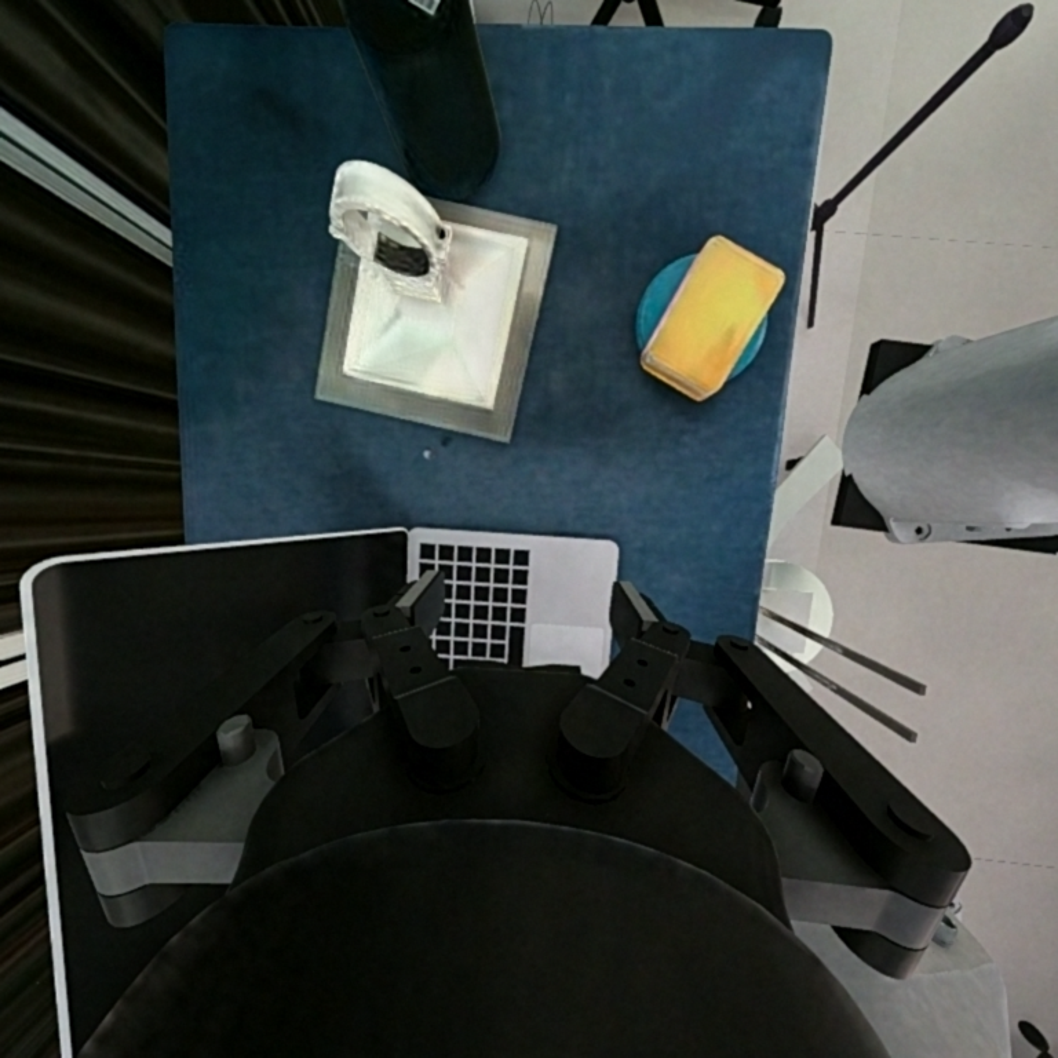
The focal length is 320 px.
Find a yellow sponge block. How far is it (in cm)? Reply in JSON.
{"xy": [719, 317], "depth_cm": 26.2}
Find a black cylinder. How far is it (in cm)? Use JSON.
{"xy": [445, 66], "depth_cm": 21.9}
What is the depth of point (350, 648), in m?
0.098
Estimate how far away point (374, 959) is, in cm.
1.9
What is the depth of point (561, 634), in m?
0.319
